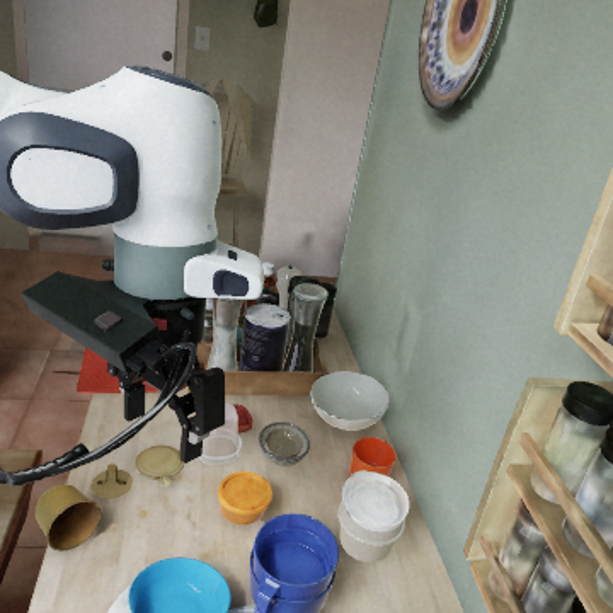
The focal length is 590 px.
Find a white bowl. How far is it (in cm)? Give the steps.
Position in the image: (348, 390)
Edges: (311, 388), (384, 412)
Span in pixels = √((384 − 311)² + (412 − 388)²) = 77 px
True span ≈ 14.2 cm
Distance = focal length × true span ÷ span in pixels = 590 × 14.2 ÷ 77 = 108.8 cm
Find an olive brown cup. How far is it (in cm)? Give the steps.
Position in the image: (70, 511)
Edges: (42, 494), (87, 539)
Span in pixels = √((87 − 42)² + (539 − 494)²) = 64 px
True span ≈ 8.4 cm
Distance = focal length × true span ÷ span in pixels = 590 × 8.4 ÷ 64 = 77.4 cm
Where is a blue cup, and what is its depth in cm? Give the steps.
Position in the image: (305, 555)
Edges: (296, 514), (296, 601)
Span in pixels = 601 − 514 = 87 px
True span ≈ 11.1 cm
Distance = focal length × true span ÷ span in pixels = 590 × 11.1 ÷ 87 = 75.3 cm
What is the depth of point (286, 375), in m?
1.11
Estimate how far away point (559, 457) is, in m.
0.47
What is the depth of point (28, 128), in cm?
41.2
